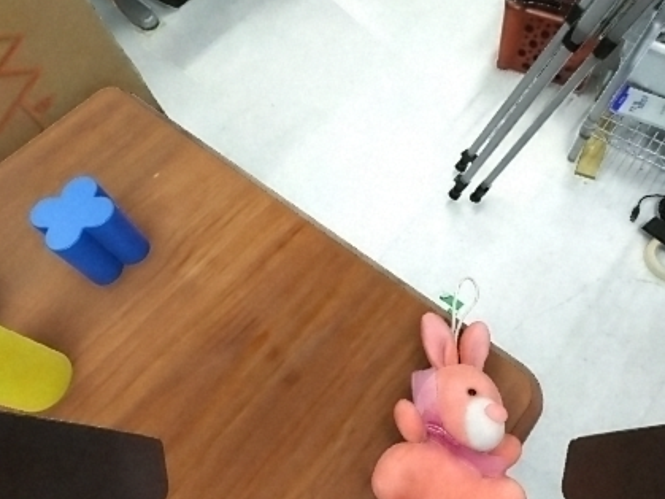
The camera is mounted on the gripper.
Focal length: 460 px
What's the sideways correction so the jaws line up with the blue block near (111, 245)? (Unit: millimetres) left: 124
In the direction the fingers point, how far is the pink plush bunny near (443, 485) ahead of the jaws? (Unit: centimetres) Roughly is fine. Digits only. 7
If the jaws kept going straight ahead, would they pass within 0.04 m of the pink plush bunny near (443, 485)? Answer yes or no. no
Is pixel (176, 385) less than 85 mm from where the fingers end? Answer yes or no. no
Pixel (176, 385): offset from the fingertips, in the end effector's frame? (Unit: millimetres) left: 85, down: 65, forward: 126
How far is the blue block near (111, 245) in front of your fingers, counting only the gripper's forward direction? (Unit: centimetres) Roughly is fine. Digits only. 16
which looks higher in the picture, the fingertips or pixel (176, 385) pixel (176, 385)
